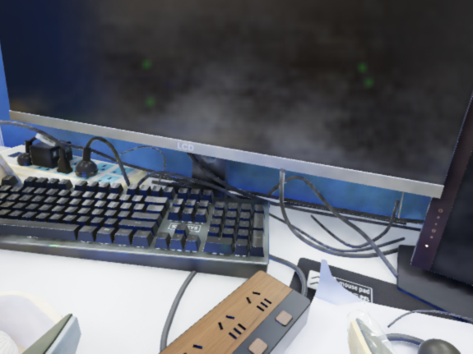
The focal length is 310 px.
Based on the hand-eye camera, up or down to aim at the spot at pixel (x=106, y=338)? Answer in a sentence. It's down.
How far would the fingers have to move in a straight line to touch the black keyboard near (x=118, y=229)? In inches, please. Answer in a sentence. The gap is 13.4 inches.
How far left/right must the TCP travel to sit in line with the spot at pixel (x=106, y=338)? In inches, please. Tell me briefly. Estimate: 4.6 inches to the left.
In gripper-forward terms, how far away is the spot at pixel (x=106, y=338) from the tips? In inches, please. Tell me briefly. Roughly 5.5 inches.
